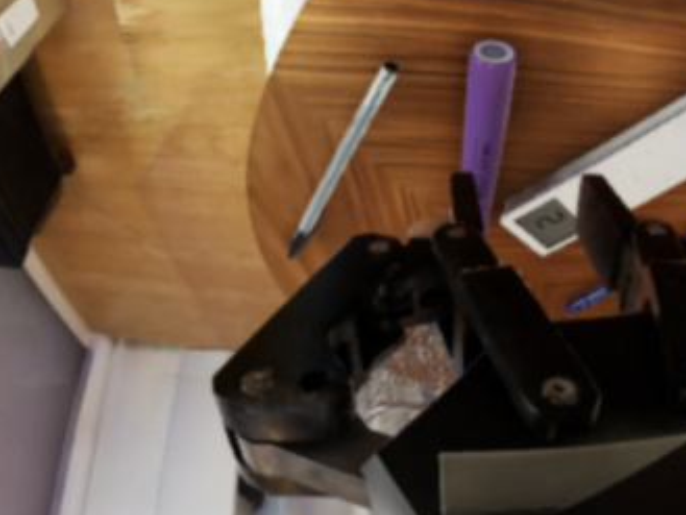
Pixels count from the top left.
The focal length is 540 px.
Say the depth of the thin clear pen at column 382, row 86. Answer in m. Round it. Approximately 0.21 m.
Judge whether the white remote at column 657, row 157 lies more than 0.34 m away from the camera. No.
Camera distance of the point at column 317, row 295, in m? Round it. Approximately 0.11 m.
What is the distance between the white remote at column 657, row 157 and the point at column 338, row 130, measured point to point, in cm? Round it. Approximately 15 cm.
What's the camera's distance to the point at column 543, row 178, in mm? Approximately 259 mm.
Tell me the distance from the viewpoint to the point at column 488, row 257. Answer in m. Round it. Approximately 0.11 m.
